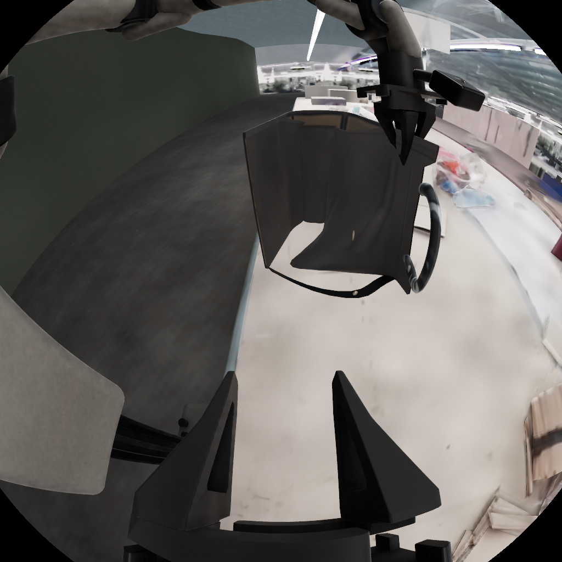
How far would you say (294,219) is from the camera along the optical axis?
45.5 cm

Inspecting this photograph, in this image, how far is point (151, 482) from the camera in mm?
48

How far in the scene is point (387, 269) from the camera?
1.162 feet

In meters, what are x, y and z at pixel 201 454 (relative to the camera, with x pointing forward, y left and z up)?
(0.063, 0.027, -0.058)

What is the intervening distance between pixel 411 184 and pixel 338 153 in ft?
0.47

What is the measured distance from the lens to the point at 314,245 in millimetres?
369

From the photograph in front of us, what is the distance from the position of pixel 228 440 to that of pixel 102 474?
0.27 m

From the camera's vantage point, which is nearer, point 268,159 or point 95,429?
point 95,429

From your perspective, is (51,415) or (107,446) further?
(107,446)

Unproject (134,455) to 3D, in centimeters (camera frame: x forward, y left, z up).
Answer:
(35.4, 31.6, -37.7)

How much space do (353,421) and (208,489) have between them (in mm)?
76

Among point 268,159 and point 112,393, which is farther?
point 268,159

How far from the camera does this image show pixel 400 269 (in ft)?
1.11

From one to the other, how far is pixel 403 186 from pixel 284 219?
0.21 meters

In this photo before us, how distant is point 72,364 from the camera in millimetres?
176

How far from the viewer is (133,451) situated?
0.37 metres

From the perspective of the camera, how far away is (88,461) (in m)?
0.16
